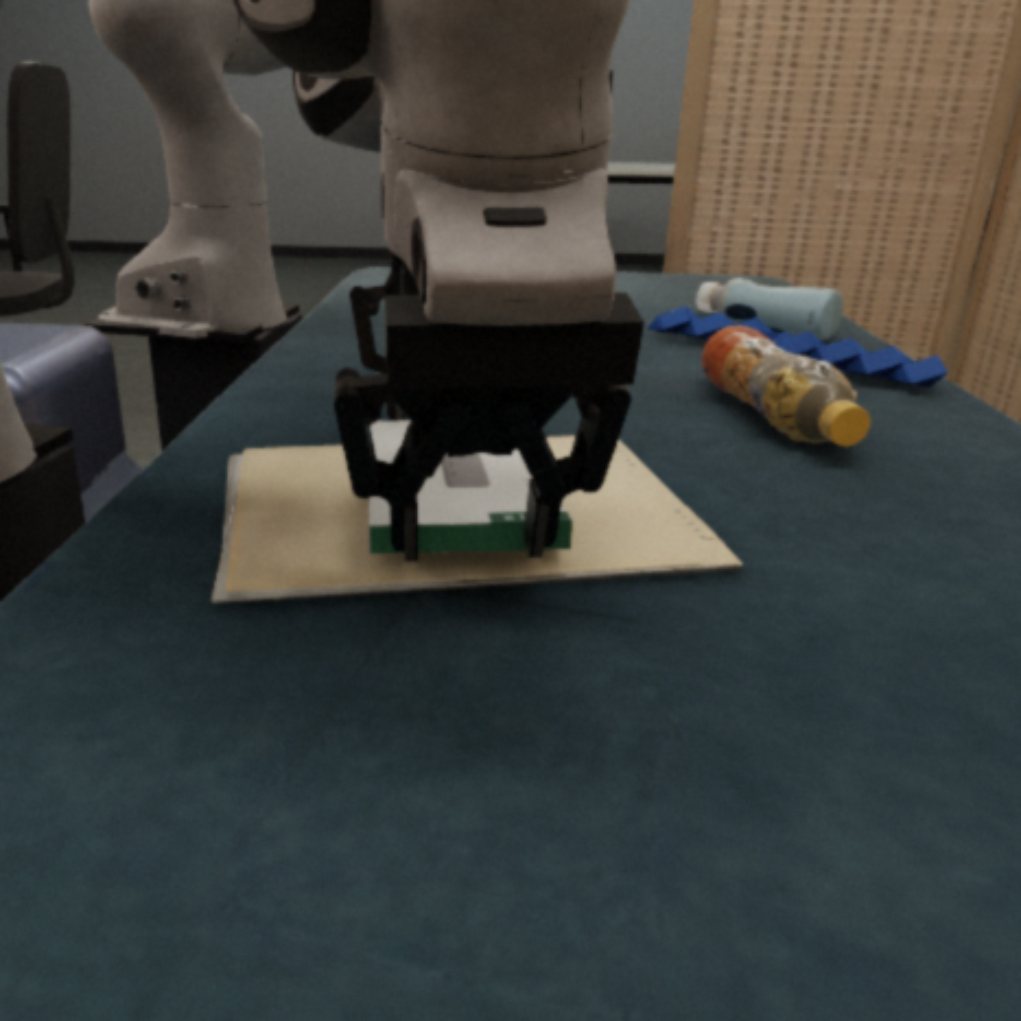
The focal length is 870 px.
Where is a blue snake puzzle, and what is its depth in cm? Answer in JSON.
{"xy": [925, 372], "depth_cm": 81.1}
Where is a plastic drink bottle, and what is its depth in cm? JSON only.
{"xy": [785, 388], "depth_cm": 67.2}
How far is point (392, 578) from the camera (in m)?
0.469
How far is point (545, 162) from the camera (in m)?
0.304
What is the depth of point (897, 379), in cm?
82.8
